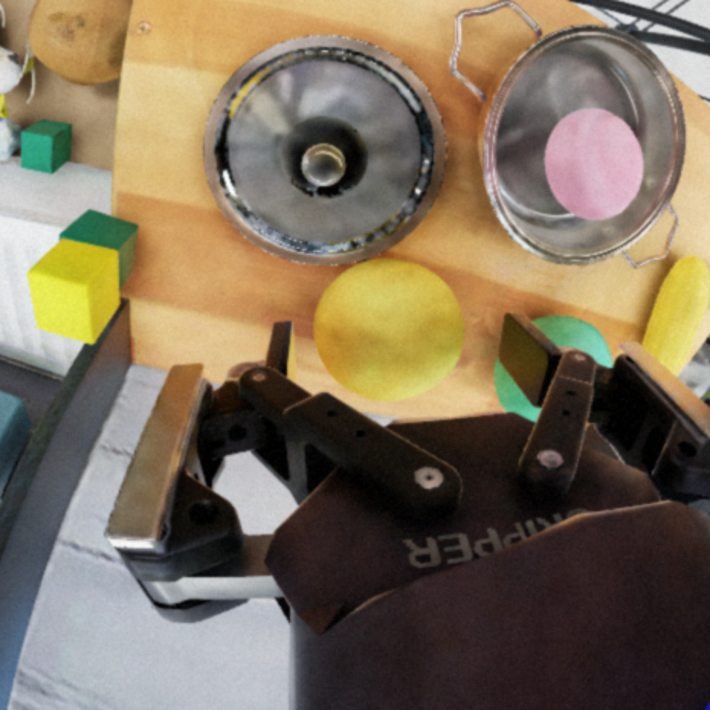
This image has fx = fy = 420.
Between the small silver pot at x=539, y=93 and the pink round toy at x=594, y=158, the lens is nearest to the pink round toy.
From the lens, the silver pot lid at x=310, y=187 is about 6.3 in away.
In this photo, of the yellow ball shaped fruit at x=406, y=310 and pixel x=600, y=374, the one closer to the camera is pixel x=600, y=374.
The distance from the camera to the yellow cube at x=63, y=290 is 4.9 in.
The camera's distance to pixel x=80, y=629 comes out to 4.7 in.
In the comparison between pixel x=208, y=312 and pixel x=370, y=319, the closer to the camera is pixel x=370, y=319.
